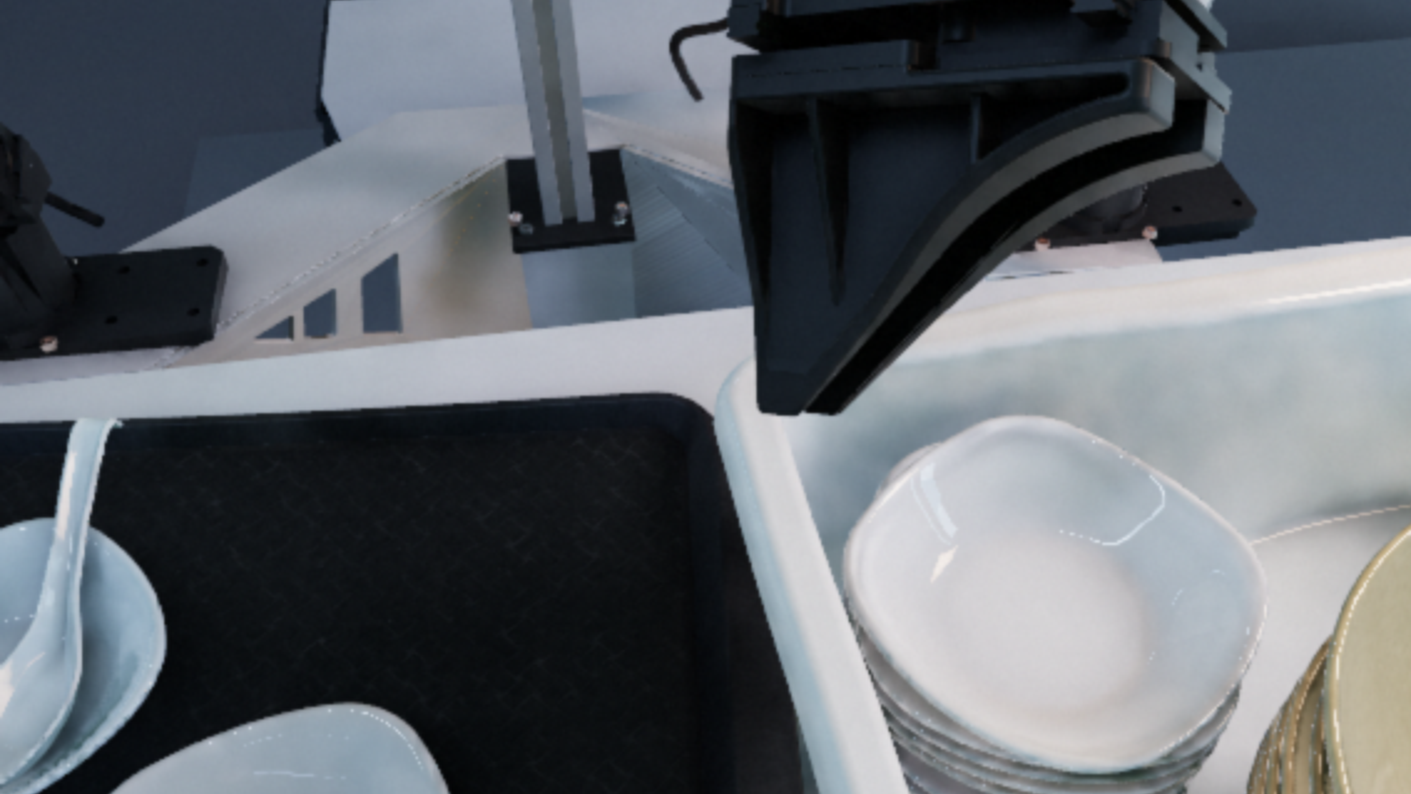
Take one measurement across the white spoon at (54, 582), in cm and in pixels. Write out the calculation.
Actual size ≈ 14.8 cm
Edge pixels: (24, 773), (81, 418)
Size in pixels = √((81 - 24)² + (773 - 418)²) = 360 px
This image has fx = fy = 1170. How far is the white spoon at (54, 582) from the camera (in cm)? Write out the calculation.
Distance from the camera = focal length · actual size / size in pixels = 1170 · 14.8 / 360 = 48.1 cm
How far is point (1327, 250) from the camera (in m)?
0.70
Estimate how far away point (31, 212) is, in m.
0.55
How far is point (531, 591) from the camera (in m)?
0.51
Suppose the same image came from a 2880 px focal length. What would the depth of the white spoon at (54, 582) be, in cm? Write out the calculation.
Distance from the camera = focal length · actual size / size in pixels = 2880 · 14.8 / 360 = 118.4 cm
